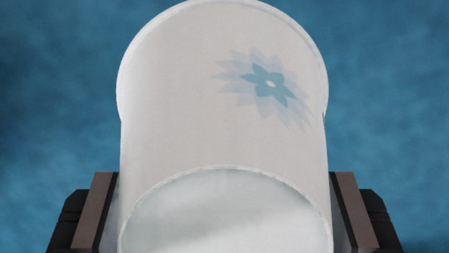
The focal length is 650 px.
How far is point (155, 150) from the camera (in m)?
0.161
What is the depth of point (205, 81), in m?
0.175
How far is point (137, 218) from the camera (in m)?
0.159
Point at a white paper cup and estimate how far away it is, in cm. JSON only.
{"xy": [231, 178], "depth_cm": 15.3}
